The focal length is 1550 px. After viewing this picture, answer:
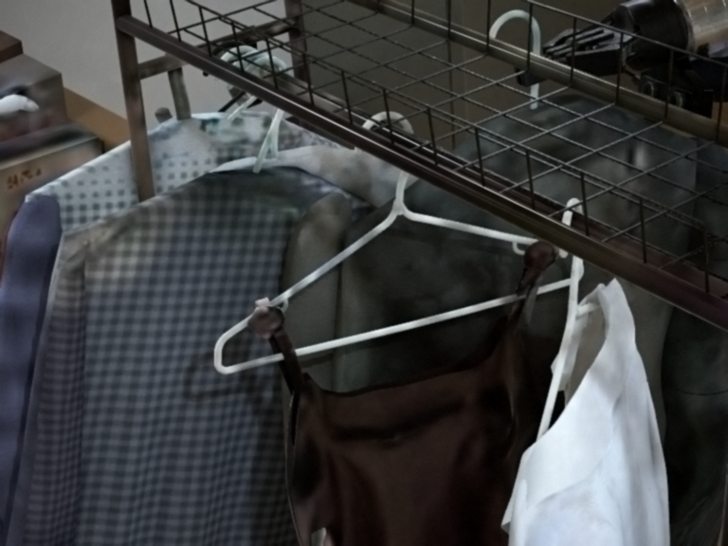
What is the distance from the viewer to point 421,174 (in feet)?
4.066

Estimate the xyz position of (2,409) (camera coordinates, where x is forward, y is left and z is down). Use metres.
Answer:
(1.731, 0.404, 0.152)

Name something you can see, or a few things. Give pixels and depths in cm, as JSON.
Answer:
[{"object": "clothes rack", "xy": [613, 254], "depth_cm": 108.7}]

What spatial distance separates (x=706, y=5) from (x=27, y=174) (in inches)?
77.44

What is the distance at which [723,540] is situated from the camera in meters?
1.082

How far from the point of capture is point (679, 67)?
165.3cm

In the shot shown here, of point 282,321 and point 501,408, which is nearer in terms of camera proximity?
point 282,321

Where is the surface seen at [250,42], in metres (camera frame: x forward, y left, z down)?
(1.701, 0.124, -0.253)

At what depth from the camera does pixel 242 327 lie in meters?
1.510

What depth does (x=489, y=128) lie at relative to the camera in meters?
1.619

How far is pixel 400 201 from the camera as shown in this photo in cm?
150.7

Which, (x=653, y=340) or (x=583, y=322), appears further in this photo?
(x=653, y=340)

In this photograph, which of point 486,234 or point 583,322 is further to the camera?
point 486,234

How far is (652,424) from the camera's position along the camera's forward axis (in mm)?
1647

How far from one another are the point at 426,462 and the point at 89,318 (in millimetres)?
387

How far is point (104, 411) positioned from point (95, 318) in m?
0.121

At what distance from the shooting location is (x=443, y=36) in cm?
151.1

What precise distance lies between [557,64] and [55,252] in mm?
606
